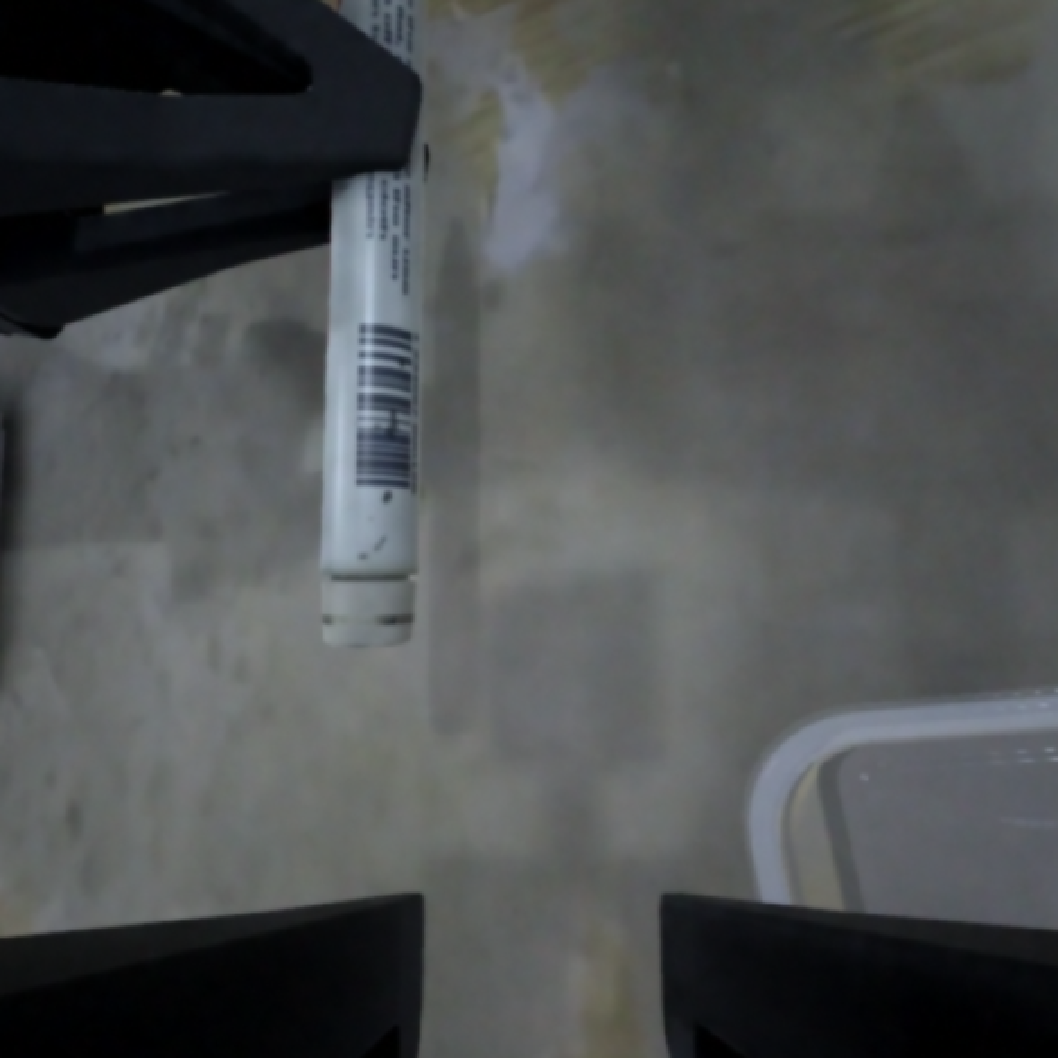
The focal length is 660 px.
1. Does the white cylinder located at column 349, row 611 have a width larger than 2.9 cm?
no
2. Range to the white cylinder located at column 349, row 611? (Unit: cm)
Its depth is about 9.3 cm.
